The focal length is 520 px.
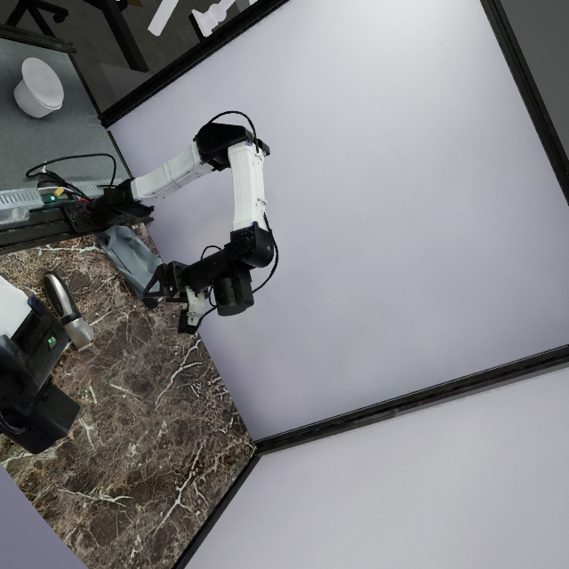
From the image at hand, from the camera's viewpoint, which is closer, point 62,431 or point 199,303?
point 62,431

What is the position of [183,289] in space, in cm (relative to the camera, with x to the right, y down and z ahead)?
(-20.0, 1.0, 102.9)

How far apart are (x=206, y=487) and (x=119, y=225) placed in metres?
0.677

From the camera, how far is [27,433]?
534 millimetres

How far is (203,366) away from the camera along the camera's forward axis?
1.390 m

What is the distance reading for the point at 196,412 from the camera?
129.6 cm

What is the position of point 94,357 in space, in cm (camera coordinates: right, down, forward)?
(-39.6, 15.3, 108.4)

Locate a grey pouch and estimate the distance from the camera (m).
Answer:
(124,246), 1.293 m

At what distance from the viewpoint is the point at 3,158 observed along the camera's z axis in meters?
1.071

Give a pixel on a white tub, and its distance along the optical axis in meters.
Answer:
[34,106], 1.154 meters

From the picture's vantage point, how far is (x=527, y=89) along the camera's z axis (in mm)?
1055

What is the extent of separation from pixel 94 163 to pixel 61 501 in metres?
0.807

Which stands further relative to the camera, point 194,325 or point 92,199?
point 92,199

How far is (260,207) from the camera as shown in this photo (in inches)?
39.46

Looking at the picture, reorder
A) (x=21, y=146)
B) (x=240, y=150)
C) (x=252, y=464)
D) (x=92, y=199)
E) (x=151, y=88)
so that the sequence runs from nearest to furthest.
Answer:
(x=240, y=150)
(x=21, y=146)
(x=92, y=199)
(x=151, y=88)
(x=252, y=464)

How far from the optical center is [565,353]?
114.1 centimetres

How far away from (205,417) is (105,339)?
1.137 ft

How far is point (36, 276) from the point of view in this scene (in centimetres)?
103.7

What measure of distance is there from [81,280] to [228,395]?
0.527 meters
